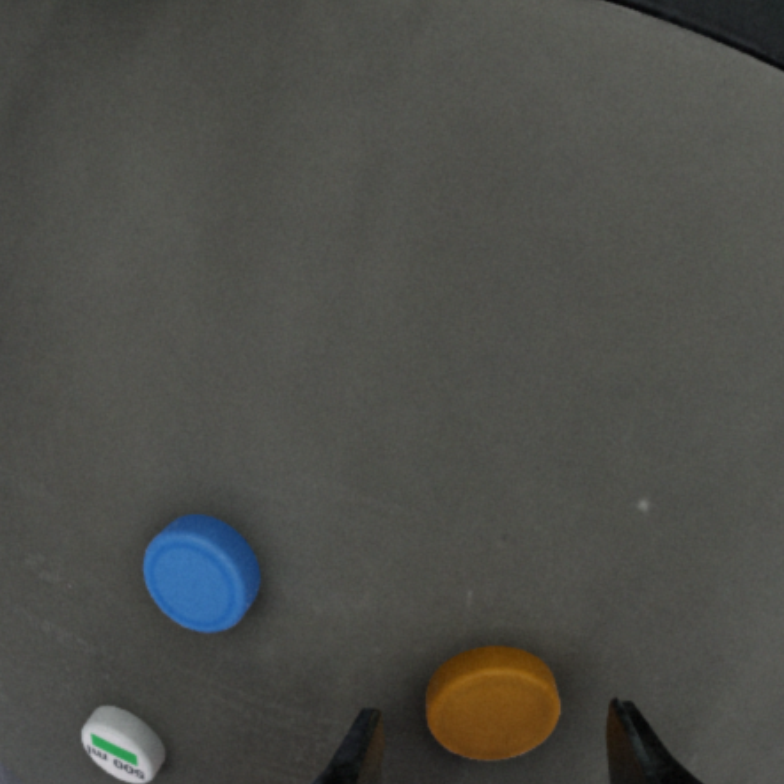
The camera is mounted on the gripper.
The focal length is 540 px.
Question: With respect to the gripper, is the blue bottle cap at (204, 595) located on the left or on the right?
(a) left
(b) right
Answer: a

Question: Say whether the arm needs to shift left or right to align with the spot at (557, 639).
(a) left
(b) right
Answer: b

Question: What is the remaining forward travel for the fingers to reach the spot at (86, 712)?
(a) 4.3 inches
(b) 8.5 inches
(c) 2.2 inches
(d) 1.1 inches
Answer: d

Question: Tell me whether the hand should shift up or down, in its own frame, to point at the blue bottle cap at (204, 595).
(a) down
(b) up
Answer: b

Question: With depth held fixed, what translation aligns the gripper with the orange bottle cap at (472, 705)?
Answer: 0.2 inches left, 0.1 inches up

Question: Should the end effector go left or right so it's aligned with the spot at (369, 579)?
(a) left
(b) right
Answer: a

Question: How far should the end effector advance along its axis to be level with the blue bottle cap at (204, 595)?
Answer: 0.5 inches

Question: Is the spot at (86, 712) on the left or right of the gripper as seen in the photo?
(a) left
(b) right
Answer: a

